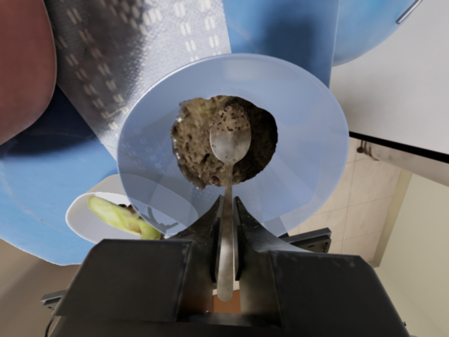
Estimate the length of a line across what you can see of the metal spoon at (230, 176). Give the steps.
Real span: about 18.5 cm
Edge pixels: (230, 102), (230, 298)
Span in the image = 298 - 102 = 196 px
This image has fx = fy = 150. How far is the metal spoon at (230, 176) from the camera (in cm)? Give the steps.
Depth = focal length * real span / span in the image = 150 * 18.5 / 196 = 14.2 cm
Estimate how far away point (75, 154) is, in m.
0.183
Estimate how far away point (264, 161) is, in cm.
20.4
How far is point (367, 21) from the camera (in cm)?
32.9
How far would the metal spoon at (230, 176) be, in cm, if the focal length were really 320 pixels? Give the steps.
Depth = focal length * real span / span in the image = 320 * 18.5 / 196 = 30.2 cm
